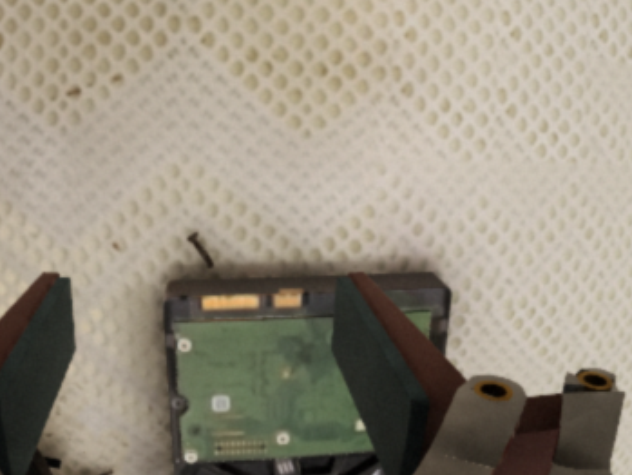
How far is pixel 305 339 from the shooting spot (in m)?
0.211

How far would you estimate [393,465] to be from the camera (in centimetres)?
10.2

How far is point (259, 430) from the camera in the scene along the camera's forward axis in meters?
0.218

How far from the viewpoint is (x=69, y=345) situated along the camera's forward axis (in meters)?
0.137

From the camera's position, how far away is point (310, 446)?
0.224m

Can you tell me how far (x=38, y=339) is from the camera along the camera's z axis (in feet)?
0.357

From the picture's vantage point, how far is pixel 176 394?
0.211 meters

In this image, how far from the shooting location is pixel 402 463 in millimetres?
99
